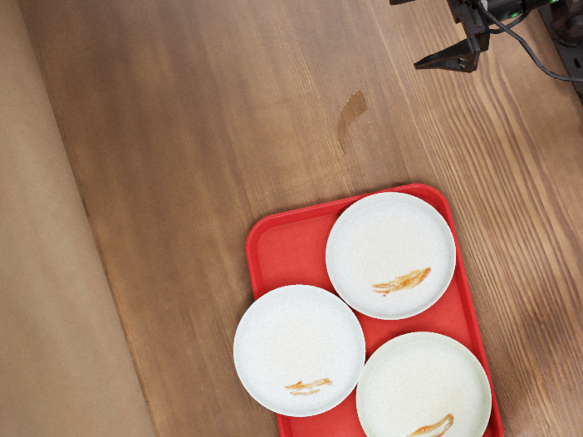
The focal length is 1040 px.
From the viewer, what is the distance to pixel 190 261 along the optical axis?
1528mm

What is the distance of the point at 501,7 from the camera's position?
131.9 centimetres

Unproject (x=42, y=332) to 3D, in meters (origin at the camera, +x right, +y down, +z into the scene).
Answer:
(-0.278, 0.128, 1.163)

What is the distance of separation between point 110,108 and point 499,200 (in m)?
0.605

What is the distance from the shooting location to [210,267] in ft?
4.993

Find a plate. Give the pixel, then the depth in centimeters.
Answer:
(434, 414), 142.8 centimeters

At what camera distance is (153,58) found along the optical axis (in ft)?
5.280

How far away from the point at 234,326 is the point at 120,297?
17.8 centimetres

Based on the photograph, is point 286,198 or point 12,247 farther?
point 286,198

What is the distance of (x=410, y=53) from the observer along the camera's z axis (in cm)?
155.9

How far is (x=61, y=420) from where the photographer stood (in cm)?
111.4

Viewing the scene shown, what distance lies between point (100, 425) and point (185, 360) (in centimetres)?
26.7

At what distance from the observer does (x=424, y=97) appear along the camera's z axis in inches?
60.66

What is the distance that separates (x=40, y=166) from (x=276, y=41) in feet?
1.362

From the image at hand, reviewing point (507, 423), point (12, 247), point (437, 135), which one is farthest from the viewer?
point (437, 135)

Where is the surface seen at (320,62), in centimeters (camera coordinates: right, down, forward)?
(4.3, -23.6, 157.4)

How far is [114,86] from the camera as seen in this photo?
1607mm

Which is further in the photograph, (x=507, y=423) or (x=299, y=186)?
(x=299, y=186)
